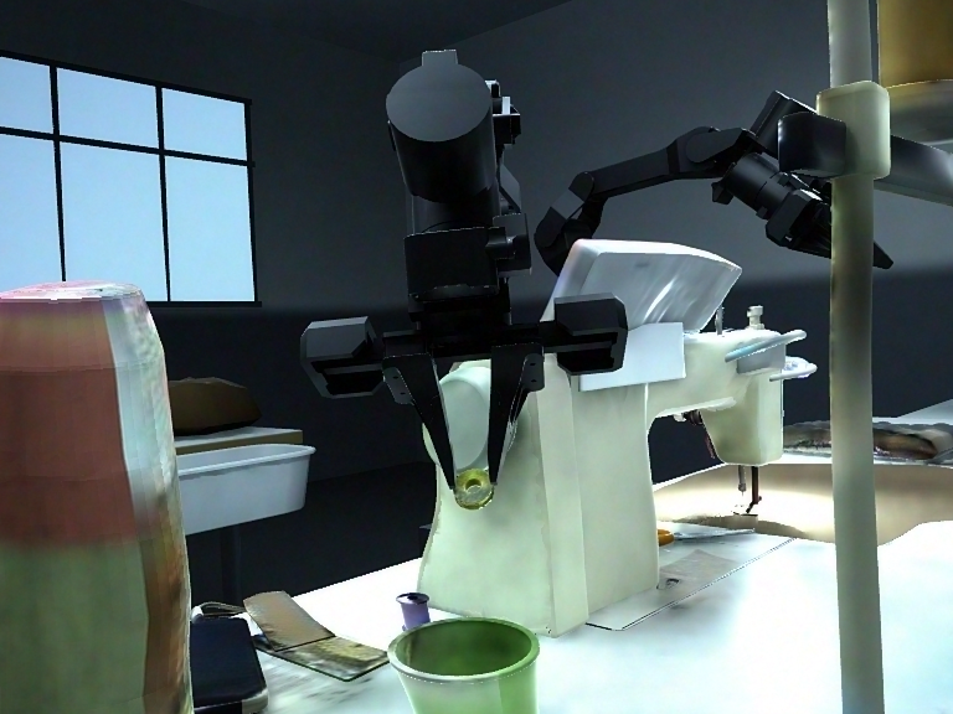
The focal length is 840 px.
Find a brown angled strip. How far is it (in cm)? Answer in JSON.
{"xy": [346, 652], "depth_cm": 59.5}
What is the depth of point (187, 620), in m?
0.399
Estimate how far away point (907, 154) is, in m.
0.401
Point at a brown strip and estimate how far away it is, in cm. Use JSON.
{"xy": [283, 629], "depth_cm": 64.5}
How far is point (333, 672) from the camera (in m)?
0.560
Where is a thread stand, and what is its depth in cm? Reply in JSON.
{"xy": [860, 148], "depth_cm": 35.6}
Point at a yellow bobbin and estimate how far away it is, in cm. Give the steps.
Location: (480, 479)
Opposite edges: (465, 472), (481, 508)
Apparent size = sqrt((481 - 465)**2 + (508 - 472)**2) = 39 px
Physical size ~ 2.2 cm
Depth = focal length * physical size / apparent size = 840 * 2.2 / 39 = 47.4 cm
